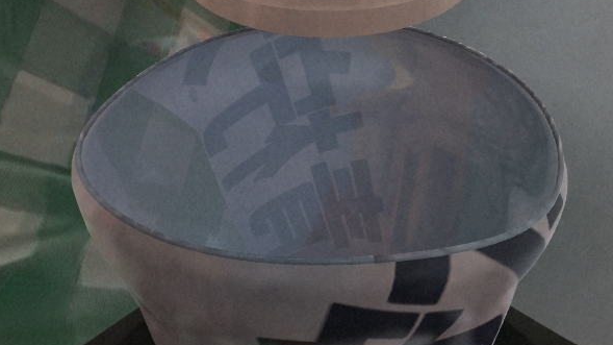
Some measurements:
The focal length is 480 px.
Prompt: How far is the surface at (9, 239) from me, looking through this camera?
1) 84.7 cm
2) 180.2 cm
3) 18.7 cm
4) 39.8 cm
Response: 3) 18.7 cm

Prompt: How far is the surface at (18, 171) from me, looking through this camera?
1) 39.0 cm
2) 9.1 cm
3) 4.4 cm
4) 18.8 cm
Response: 4) 18.8 cm

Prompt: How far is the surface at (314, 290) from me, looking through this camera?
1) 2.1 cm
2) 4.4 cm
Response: 2) 4.4 cm

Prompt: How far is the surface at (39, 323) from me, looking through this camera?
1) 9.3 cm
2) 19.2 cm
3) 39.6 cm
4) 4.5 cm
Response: 2) 19.2 cm

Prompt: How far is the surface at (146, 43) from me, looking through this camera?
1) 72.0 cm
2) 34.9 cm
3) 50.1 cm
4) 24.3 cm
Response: 4) 24.3 cm

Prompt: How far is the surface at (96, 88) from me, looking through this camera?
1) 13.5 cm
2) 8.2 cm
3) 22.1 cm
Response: 3) 22.1 cm

